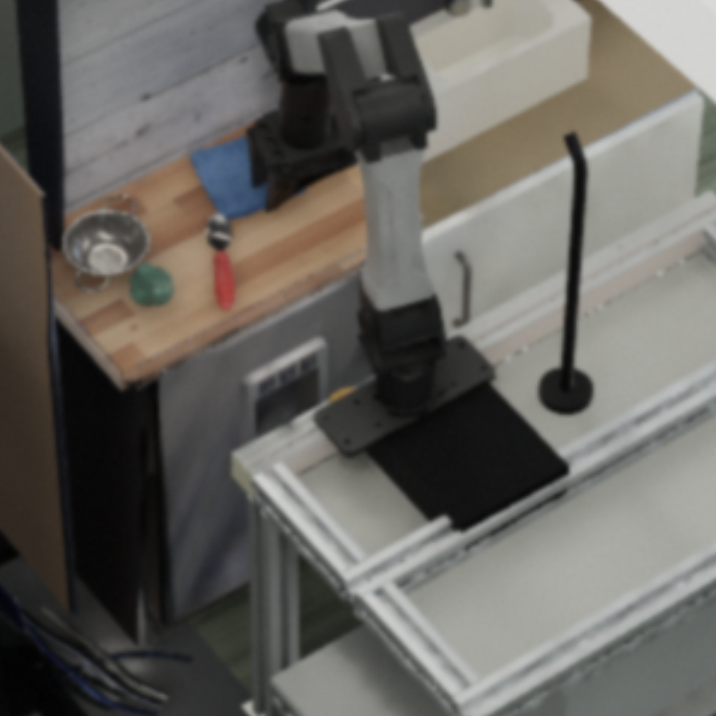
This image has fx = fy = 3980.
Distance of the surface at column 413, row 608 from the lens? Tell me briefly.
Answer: 4.1 m from the camera.
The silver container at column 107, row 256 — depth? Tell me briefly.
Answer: Its depth is about 4.4 m.
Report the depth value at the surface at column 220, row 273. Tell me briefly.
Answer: I'd estimate 4.4 m.
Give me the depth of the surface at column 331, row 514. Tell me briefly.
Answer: Its depth is about 4.2 m.
